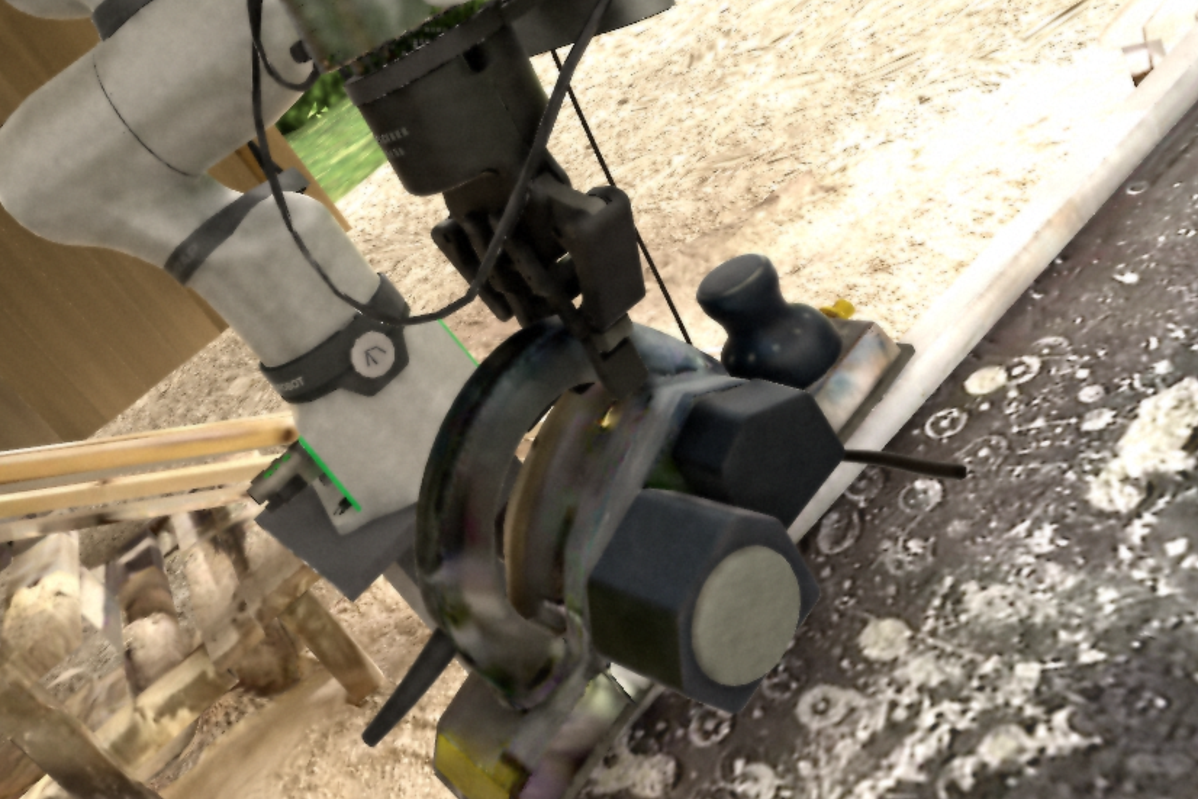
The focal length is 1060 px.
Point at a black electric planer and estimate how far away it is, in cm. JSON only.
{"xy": [651, 566], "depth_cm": 43.4}
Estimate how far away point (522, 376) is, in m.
0.465
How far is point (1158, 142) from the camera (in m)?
0.649
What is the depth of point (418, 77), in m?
0.419
